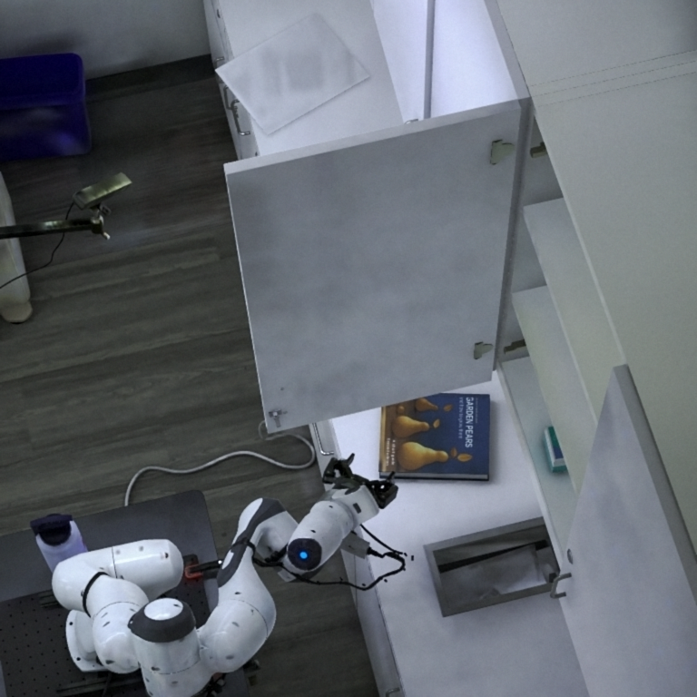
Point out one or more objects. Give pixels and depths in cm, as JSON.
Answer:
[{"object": "overhead cabinet door", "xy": [338, 252], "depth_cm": 276.7}, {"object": "white paper sheet", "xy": [309, 78], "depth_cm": 424.6}]

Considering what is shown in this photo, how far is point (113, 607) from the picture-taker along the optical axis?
10.448 ft

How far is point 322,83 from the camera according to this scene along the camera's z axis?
4.239 m

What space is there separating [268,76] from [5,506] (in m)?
1.385

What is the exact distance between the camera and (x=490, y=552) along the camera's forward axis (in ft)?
12.401

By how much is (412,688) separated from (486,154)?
136.4 centimetres

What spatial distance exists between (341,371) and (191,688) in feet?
2.055

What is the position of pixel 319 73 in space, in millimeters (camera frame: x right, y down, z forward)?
(-72, -674, 4253)

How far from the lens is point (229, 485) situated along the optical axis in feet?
15.438

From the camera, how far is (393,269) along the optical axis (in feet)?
9.374

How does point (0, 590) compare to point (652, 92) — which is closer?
point (652, 92)

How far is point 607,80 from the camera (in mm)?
2551

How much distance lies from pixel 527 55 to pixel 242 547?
116.9 centimetres

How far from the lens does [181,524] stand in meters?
3.856

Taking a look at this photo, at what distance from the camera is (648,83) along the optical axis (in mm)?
2547

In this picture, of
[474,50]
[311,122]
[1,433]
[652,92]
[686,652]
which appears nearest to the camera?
[686,652]

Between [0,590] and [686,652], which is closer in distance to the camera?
[686,652]

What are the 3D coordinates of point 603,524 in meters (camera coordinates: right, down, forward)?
(0.385, 0.265, 2.619)
